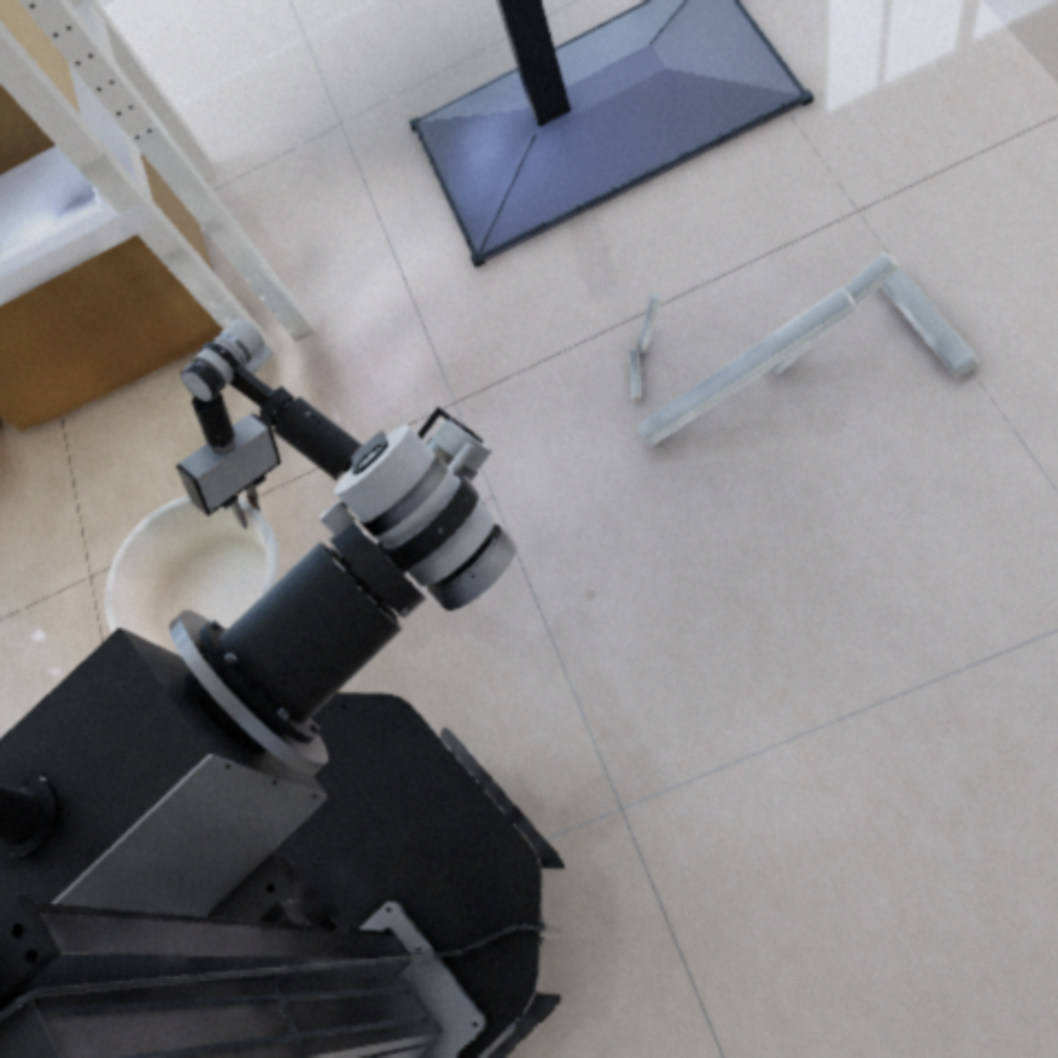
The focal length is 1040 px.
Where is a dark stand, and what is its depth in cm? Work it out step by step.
Position in the image: (565, 159)
Endpoints: (430, 161), (744, 6)
Size in the image = sqrt((744 - 430)**2 + (161 - 6)**2) = 350 px
Actual size ~ 69.8 cm
Depth = focal length * actual size / size in the image = 1040 * 69.8 / 350 = 207.4 cm
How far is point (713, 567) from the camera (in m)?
1.704
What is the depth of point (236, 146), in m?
2.409
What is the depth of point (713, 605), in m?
1.681
